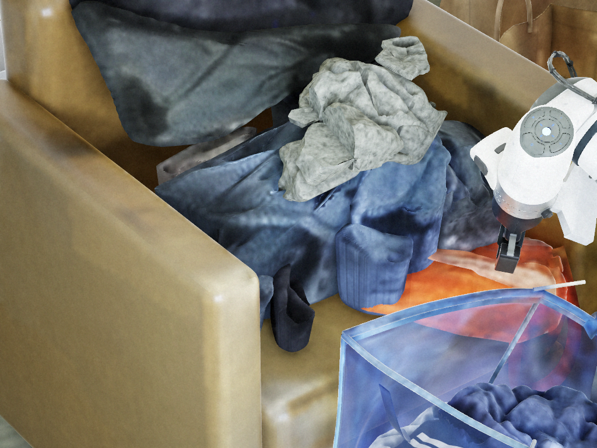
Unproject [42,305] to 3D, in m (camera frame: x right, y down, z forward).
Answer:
(-0.390, 0.125, 3.291)

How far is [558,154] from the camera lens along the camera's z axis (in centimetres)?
275.9

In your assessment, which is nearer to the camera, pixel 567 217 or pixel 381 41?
pixel 567 217

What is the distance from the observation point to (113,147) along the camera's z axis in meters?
3.375

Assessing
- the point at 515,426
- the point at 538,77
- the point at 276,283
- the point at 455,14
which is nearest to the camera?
the point at 515,426

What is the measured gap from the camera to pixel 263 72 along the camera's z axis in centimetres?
319.4

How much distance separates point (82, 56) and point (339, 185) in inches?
18.43

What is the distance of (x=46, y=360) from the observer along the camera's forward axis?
3.352 metres

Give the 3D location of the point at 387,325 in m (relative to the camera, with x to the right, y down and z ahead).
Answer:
(0.118, 0.134, 2.867)

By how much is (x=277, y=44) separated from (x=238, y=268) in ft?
1.521

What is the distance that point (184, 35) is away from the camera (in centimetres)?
319.6

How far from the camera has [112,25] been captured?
10.388ft

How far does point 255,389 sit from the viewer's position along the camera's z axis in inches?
117.02

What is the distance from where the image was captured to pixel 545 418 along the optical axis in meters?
2.905

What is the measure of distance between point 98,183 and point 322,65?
394 mm

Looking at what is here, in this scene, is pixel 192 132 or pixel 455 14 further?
pixel 455 14

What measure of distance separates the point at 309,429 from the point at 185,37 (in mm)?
610
